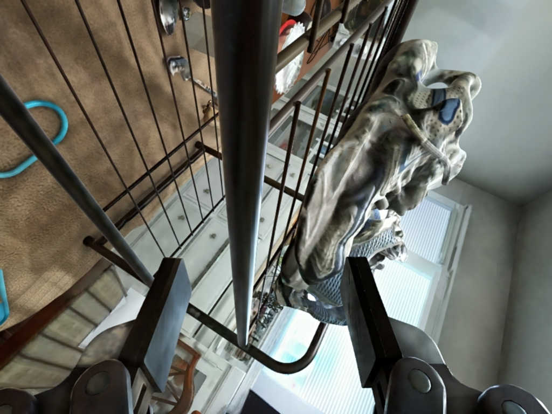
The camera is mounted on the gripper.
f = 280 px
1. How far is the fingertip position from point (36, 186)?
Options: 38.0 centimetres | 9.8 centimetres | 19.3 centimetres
38.0 centimetres
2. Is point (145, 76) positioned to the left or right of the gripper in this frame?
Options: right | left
left
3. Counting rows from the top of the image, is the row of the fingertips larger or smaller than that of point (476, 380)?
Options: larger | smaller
smaller
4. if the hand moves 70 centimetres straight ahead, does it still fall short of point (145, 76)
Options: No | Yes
No
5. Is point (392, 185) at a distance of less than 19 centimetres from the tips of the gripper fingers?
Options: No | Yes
Yes
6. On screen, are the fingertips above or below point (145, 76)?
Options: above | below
below
